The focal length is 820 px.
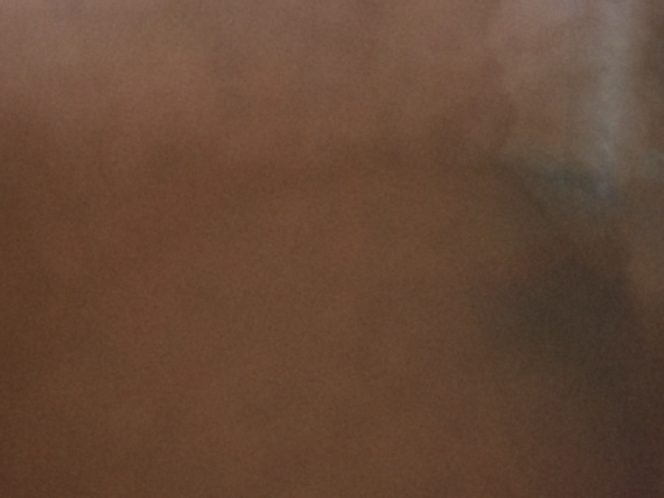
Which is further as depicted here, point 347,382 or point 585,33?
point 347,382

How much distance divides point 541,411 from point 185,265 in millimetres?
120

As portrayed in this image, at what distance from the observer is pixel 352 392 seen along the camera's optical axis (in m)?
0.241

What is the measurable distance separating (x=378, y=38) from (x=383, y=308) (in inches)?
3.31

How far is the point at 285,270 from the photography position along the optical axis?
27.3cm

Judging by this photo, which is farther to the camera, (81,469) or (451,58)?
(451,58)

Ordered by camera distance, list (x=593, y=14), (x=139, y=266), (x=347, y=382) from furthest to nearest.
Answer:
(x=139, y=266)
(x=347, y=382)
(x=593, y=14)

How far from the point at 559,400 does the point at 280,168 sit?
11.6 cm

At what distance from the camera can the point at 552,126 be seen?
245mm

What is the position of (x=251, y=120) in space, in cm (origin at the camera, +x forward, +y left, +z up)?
(26.2, 2.6, 4.1)

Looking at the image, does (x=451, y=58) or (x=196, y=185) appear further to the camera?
(x=196, y=185)

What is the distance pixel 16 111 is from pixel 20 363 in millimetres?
71

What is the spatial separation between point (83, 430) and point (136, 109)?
0.094 metres

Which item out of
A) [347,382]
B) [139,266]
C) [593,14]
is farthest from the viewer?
[139,266]

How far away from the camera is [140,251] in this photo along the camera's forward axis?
266mm

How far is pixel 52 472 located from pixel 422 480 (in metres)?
0.099

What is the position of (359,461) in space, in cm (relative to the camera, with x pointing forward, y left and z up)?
(22.3, -0.8, -5.8)

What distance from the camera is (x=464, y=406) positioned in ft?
0.756

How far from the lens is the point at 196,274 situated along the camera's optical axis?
10.56 inches

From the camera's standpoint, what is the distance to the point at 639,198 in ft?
0.774

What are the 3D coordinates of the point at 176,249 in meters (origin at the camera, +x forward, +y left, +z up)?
(0.269, 0.051, 0.000)

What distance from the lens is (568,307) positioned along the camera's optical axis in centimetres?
24.4

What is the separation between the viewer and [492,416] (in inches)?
8.92
